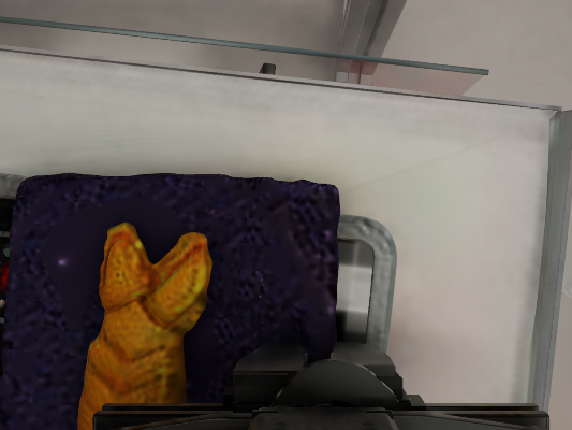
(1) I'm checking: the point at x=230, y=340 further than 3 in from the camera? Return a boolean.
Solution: true
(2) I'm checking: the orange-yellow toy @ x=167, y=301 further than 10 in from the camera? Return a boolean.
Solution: false
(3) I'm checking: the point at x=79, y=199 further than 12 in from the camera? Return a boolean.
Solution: false
